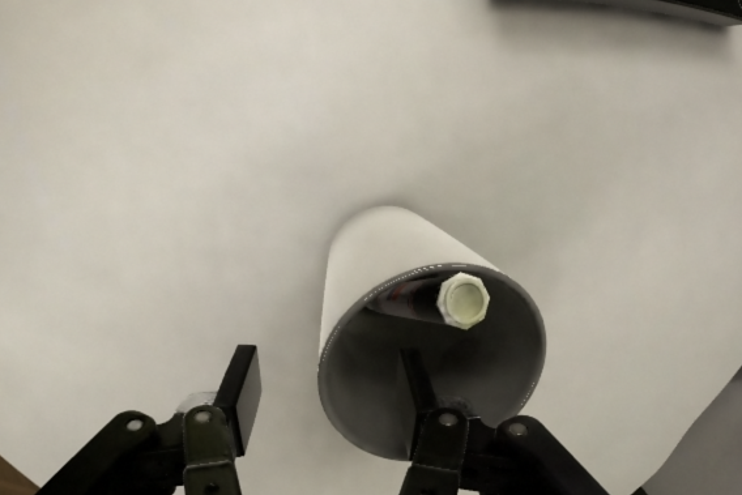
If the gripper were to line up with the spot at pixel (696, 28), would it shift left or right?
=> Aligning the TCP with the spot at pixel (696, 28) requires a shift to the right.
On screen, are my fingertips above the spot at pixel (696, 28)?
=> No.
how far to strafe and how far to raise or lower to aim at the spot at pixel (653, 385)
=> The horizontal and vertical correction to target the spot at pixel (653, 385) is 30.7 cm to the right and 13.8 cm down.
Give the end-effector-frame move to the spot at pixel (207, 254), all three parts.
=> Getting the fingertips onto the spot at pixel (207, 254) requires moving 7.9 cm to the left, 0.6 cm up and 10.9 cm forward.
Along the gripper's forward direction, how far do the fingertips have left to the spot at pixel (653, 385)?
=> Ignoring sideways offset, the spot at pixel (653, 385) is ahead of the fingertips along the tool axis by 12.8 cm.
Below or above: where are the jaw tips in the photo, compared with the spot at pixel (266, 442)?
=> In the photo, the jaw tips are above the spot at pixel (266, 442).
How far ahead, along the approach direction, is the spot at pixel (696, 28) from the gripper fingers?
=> Counting only the direction the gripper points, the spot at pixel (696, 28) is ahead of the jaw tips by 13.3 cm.
